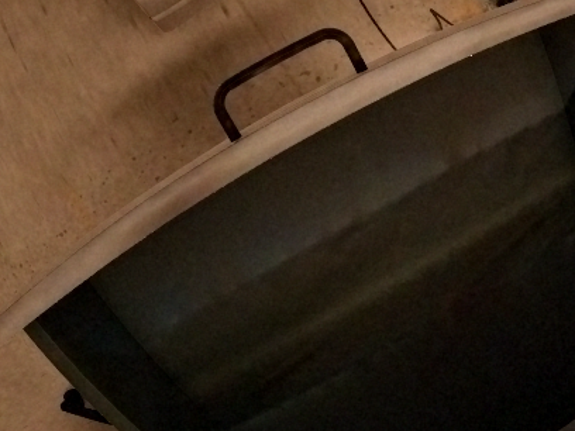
the spot at [551, 20] or the spot at [412, 292] in front - The spot at [551, 20].
nearest to cam (the spot at [398, 61]|the drawer @ [395, 262]) - The spot at [398, 61].
shallower of the spot at [128, 413] and the spot at [188, 407] - The spot at [128, 413].
